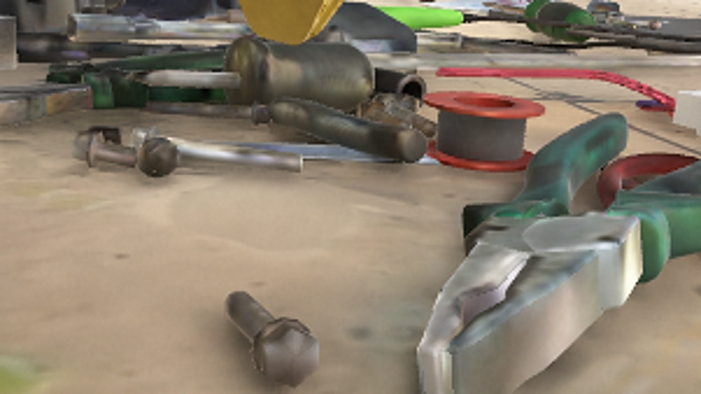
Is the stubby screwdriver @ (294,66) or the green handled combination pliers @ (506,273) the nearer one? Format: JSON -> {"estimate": "green handled combination pliers"}
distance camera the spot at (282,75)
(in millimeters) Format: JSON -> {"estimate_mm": 323}
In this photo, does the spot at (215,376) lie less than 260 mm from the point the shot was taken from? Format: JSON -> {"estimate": true}
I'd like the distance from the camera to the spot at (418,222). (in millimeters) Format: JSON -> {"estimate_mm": 217}
